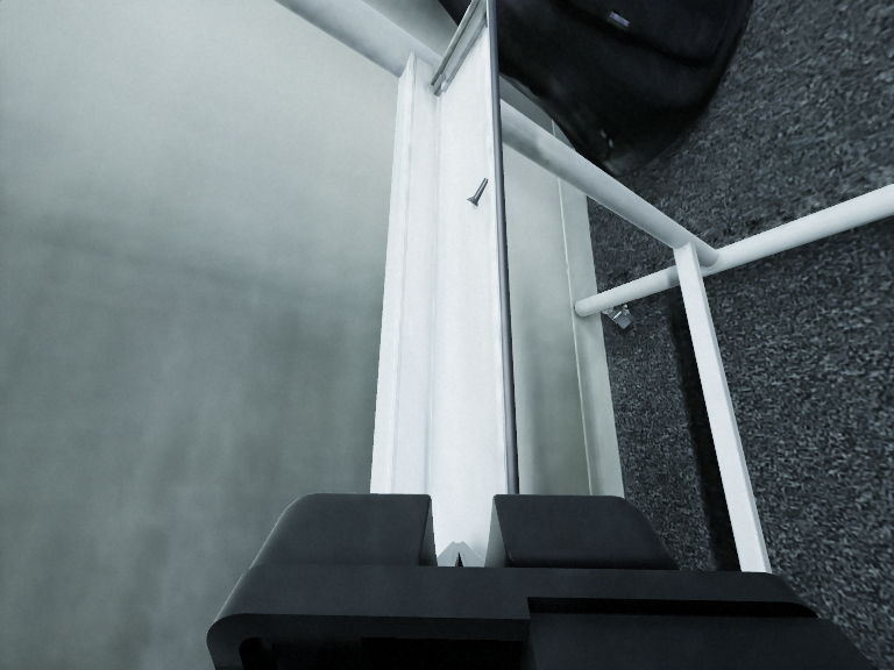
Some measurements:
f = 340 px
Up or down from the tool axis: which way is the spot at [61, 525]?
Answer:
down
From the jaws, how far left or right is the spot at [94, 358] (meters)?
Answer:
left 0.368
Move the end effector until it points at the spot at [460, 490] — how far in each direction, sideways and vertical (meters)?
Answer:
right 0.002 and up 0.004
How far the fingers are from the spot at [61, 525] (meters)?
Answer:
0.401
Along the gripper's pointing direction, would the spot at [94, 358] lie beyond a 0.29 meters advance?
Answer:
No.
